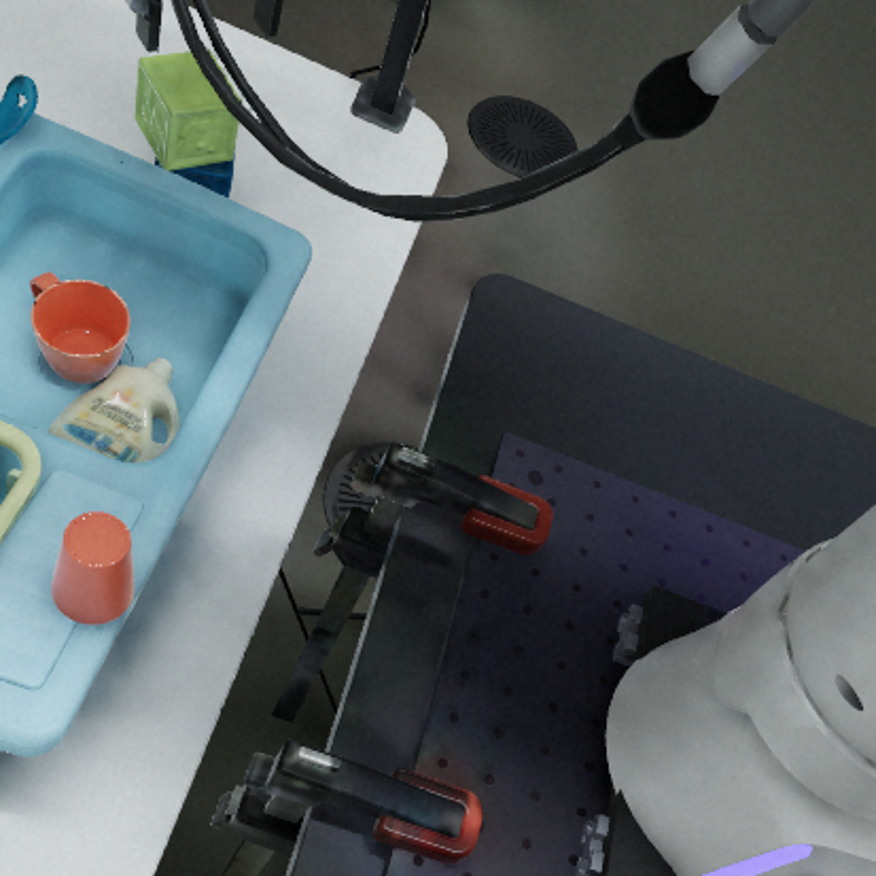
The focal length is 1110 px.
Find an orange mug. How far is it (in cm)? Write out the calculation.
Position in the image: (64, 314)
Opposite edges: (79, 279), (79, 383)
Apparent size = 383 − 279 = 104 px
Real size ≈ 6.4 cm
Distance = focal length × real size ÷ apparent size = 1110 × 6.4 ÷ 104 = 68.3 cm
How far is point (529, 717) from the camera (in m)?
0.581
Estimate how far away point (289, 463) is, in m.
0.763
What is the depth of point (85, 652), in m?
0.555
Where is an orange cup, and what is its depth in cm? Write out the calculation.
Position in the image: (92, 552)
Opposite edges: (55, 568), (133, 568)
Apparent size = 133 − 55 = 78 px
Real size ≈ 3.6 cm
Distance = focal length × real size ÷ apparent size = 1110 × 3.6 ÷ 78 = 51.2 cm
